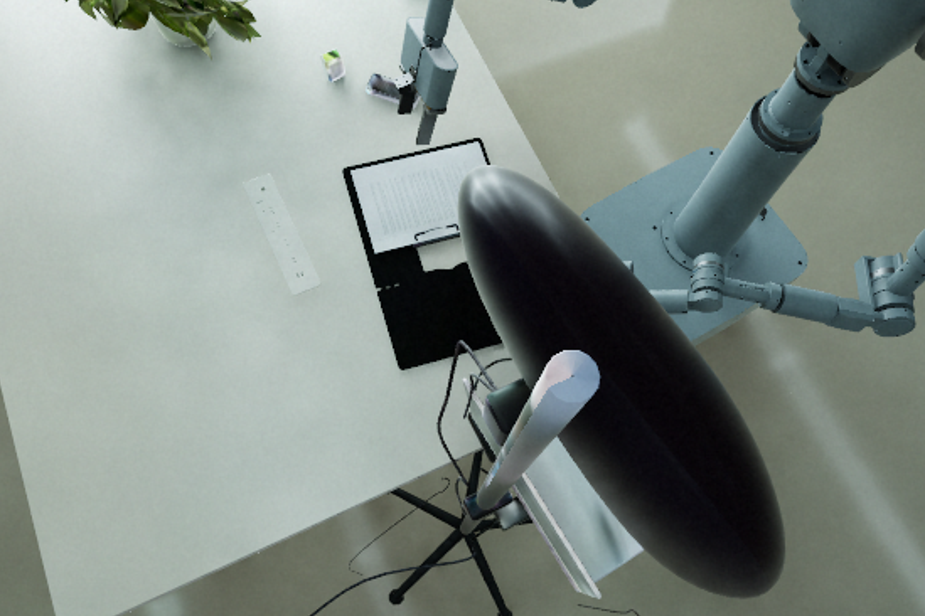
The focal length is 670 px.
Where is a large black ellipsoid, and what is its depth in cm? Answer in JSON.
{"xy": [718, 493], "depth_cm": 54.1}
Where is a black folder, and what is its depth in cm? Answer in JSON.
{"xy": [427, 310], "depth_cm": 140.0}
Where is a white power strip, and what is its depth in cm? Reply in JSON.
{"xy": [300, 273], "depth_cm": 140.8}
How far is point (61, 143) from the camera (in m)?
1.47
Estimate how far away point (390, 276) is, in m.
1.42
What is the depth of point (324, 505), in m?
1.27
